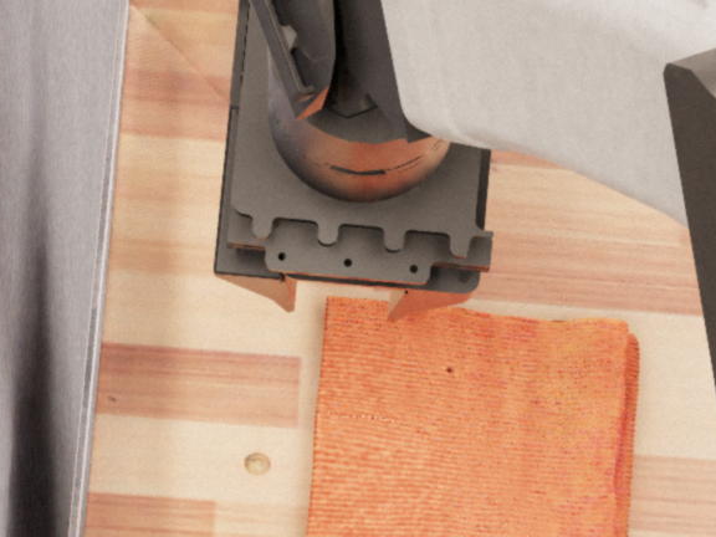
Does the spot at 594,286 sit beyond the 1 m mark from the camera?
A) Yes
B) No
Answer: A
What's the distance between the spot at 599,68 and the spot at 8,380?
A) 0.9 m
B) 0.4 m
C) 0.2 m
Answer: B
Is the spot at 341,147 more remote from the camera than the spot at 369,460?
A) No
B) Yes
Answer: A
